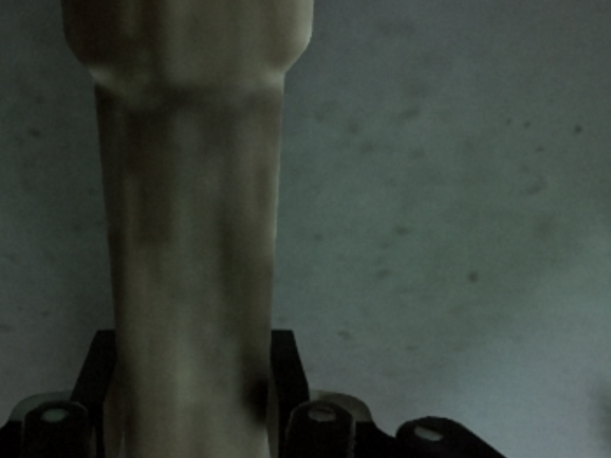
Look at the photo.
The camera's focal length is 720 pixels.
So how far is the beige tapered cylinder at (182, 111) from the surface at (463, 21) (centimeters)? Round it. 8 cm
depth from camera for the surface at (305, 18)
I need it in centimeters. Round it. 11 cm
Need to know if the surface at (449, 271) is further from the camera than the beige tapered cylinder at (182, 111). yes
